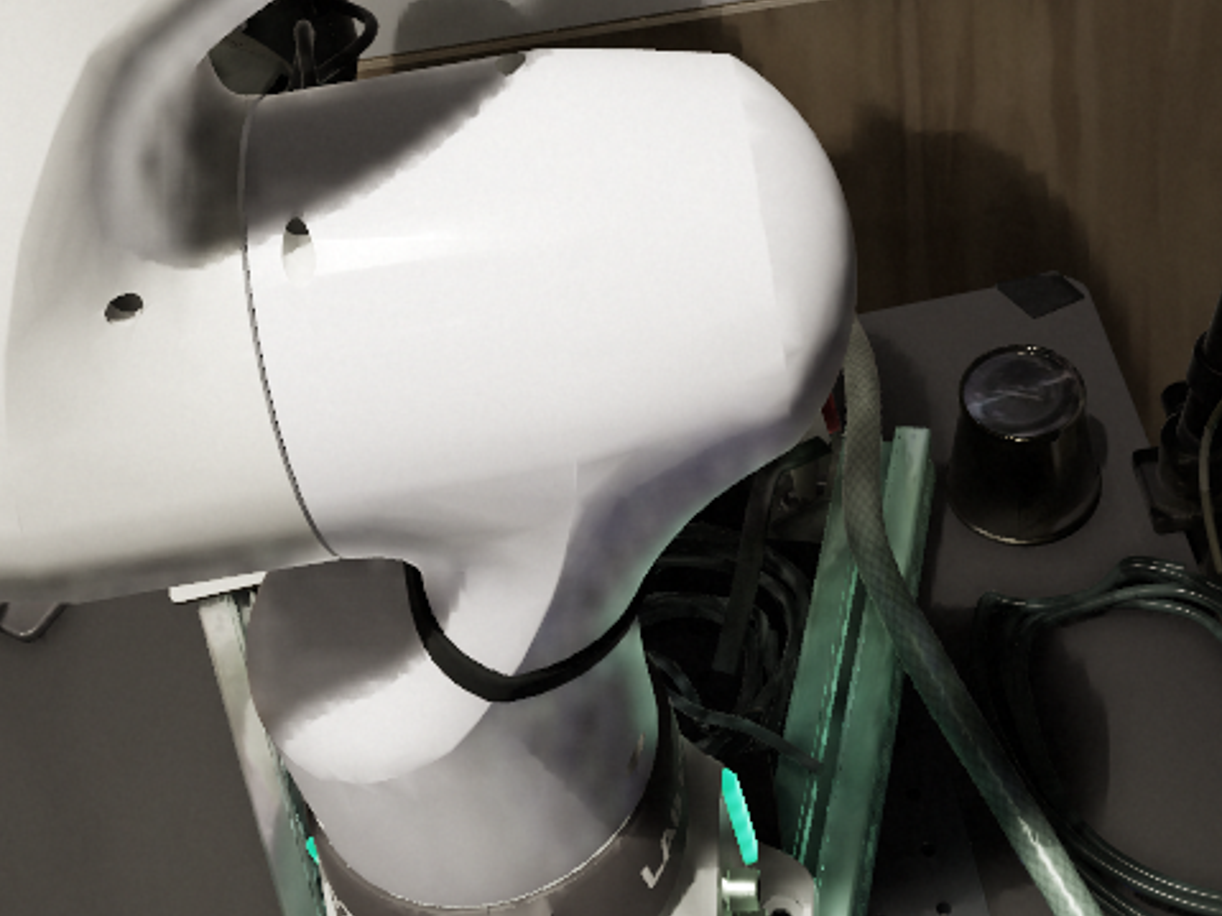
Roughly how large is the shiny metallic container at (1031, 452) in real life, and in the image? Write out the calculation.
Actual size ≈ 9.1 cm
Opposite edges: (1023, 345), (1023, 545)
Apparent size = 545 - 345 = 200 px
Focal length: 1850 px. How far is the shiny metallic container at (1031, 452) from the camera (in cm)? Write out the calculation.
Depth = focal length × actual size / apparent size = 1850 × 9.1 / 200 = 84.2 cm
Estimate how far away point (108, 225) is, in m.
0.360
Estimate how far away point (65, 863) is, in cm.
80.8
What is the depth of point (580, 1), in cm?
121.5
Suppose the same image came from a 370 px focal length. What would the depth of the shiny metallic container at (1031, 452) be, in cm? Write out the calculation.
Depth = focal length × actual size / apparent size = 370 × 9.1 / 200 = 16.8 cm
